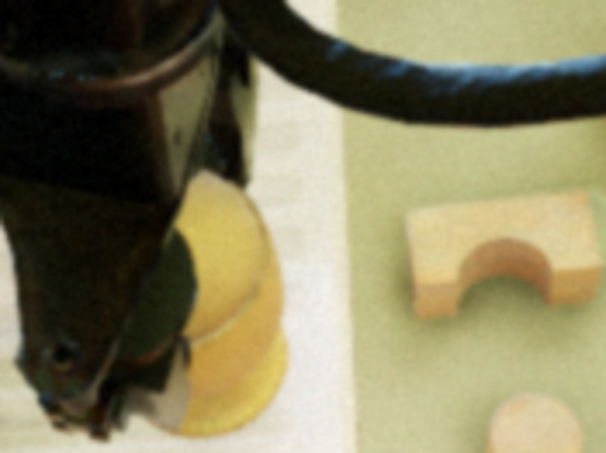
Operator: Need the closer of the spot at pixel (157, 333) and the wooden arch at (562, 271) to the camera.
Robot: the spot at pixel (157, 333)
Operator: Depth estimate for the spot at pixel (77, 357), please.
Robot: 203 mm
Operator: which is nearer, the spot at pixel (303, 53) or the spot at pixel (36, 319)
Robot: the spot at pixel (303, 53)
Operator: Give me the difference in range between the spot at pixel (538, 212) and the spot at pixel (143, 375), the first being farther.
Robot: 222 mm
Operator: camera to the spot at pixel (521, 91) distance pls
Robot: 123 mm
Operator: I need the actual distance from the spot at pixel (538, 212) to the spot at pixel (36, 319), not the on-screen one.
Robot: 265 mm
Operator: Give an estimate of the distance between the wooden arch at (562, 271) and the spot at pixel (143, 375).
Robot: 240 mm
